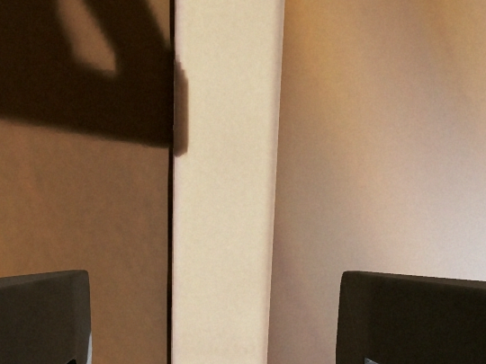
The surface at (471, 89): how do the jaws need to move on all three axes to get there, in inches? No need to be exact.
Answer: Right 2 inches; up 1 inch; forward 2 inches.
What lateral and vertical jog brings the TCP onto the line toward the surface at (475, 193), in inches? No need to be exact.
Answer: Right 2 inches; up 0 inches.
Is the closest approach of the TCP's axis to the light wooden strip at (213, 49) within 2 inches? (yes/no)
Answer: Yes.
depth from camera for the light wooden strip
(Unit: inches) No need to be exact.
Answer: 5 inches.
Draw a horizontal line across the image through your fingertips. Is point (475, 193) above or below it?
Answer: In the image, point (475, 193) is above the fingertips.
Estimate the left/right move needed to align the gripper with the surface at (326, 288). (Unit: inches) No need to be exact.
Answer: Right 1 inch.
